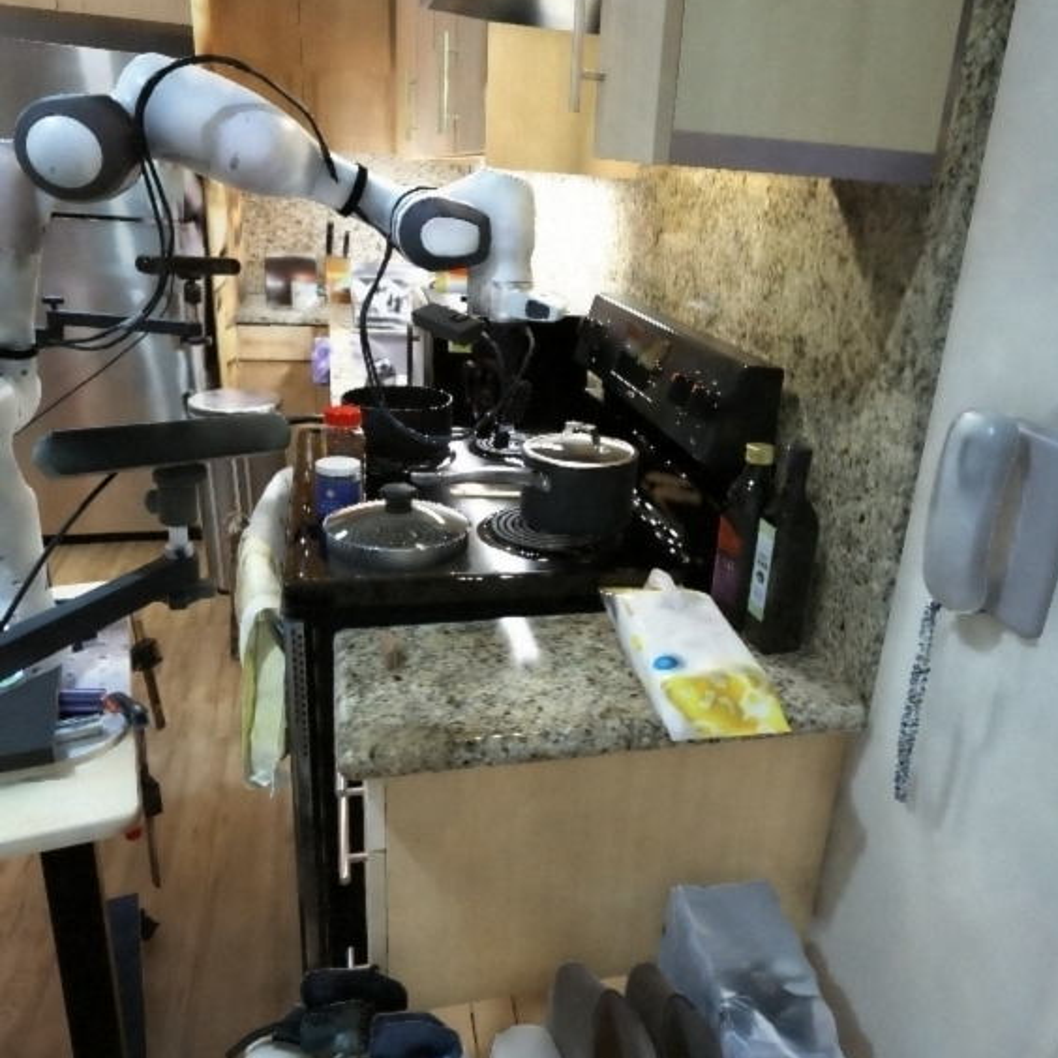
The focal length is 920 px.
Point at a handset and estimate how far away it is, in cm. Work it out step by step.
Position in the image: (953, 539)
Edges: (944, 605), (987, 407)
Size in pixels = sqrt((987 - 944)^2 + (605 - 407)^2) = 203 px
True size ≈ 18.9 cm
Distance = focal length * true size / size in pixels = 920 * 18.9 / 203 = 85.7 cm
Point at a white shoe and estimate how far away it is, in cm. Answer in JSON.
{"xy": [522, 1055], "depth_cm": 102.3}
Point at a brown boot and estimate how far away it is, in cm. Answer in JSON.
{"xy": [576, 1019], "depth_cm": 100.7}
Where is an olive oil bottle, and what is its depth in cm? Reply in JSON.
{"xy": [743, 513], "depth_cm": 119.5}
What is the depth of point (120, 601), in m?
0.67
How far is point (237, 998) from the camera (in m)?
1.66
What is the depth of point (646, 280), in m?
1.81
